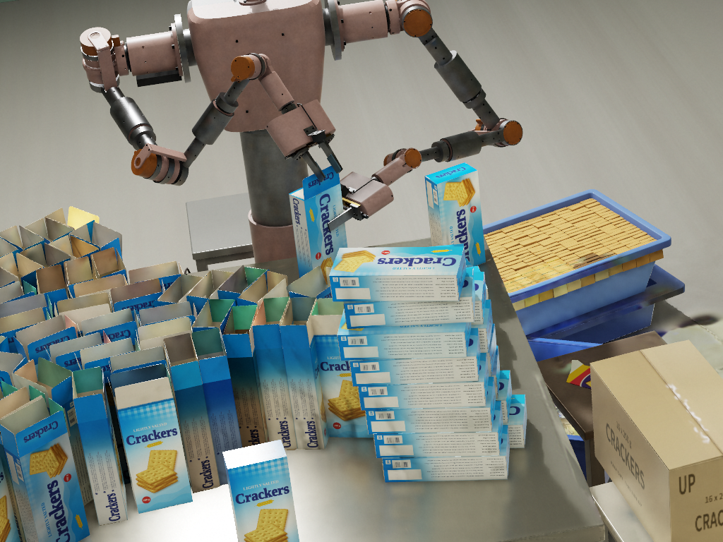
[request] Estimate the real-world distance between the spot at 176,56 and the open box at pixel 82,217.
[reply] Approx. 1.6 feet.
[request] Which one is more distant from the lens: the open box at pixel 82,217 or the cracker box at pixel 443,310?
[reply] The open box.
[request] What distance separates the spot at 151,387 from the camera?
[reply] Approx. 11.8 feet.
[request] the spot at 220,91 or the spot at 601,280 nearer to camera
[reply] The spot at 220,91.
